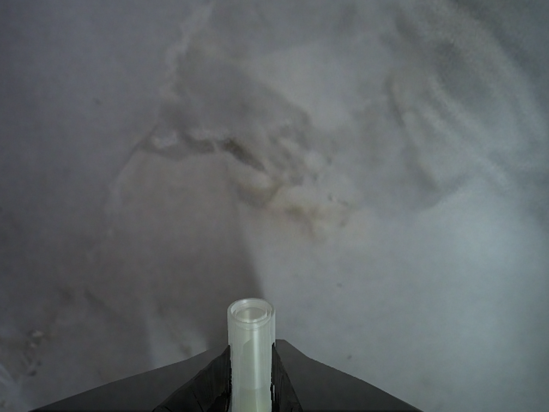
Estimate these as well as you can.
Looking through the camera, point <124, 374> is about 5.5 in away.
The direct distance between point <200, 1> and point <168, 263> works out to 3.3 in.
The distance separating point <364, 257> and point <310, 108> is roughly 2.0 in.
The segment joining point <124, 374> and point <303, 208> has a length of 3.9 in.
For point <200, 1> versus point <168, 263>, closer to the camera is point <200, 1>.
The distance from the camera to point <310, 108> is 4.2 in.
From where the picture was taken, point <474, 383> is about 5.1 in away.
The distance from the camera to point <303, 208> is 4.6 in.
